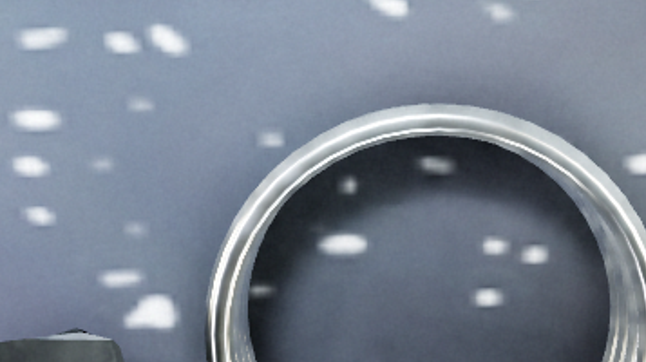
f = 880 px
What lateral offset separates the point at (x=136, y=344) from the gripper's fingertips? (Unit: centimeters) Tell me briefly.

Probably 4.4 cm to the left.

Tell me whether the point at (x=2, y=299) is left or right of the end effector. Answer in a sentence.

For the point at (x=2, y=299), it's left.

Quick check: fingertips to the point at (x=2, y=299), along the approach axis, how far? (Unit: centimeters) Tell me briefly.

1.4 cm along the approach axis.

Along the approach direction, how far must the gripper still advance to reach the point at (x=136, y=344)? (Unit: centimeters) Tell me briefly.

Approx. 1.1 cm.

